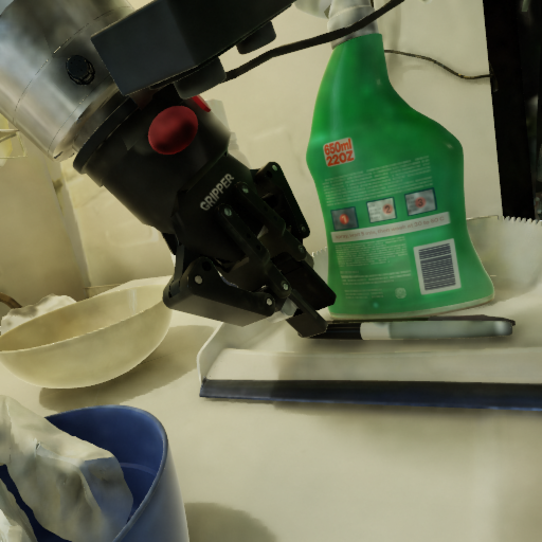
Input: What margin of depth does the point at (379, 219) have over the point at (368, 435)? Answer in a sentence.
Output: The depth offset of the point at (379, 219) relative to the point at (368, 435) is 100 mm.
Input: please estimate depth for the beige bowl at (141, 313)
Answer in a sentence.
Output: From the lens, the beige bowl at (141, 313) is about 299 mm away.
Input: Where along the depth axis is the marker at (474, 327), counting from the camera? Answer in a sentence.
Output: Measured from the camera, the marker at (474, 327) is 237 mm away.
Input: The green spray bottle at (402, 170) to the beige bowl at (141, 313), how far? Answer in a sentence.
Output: The green spray bottle at (402, 170) and the beige bowl at (141, 313) are 212 mm apart.
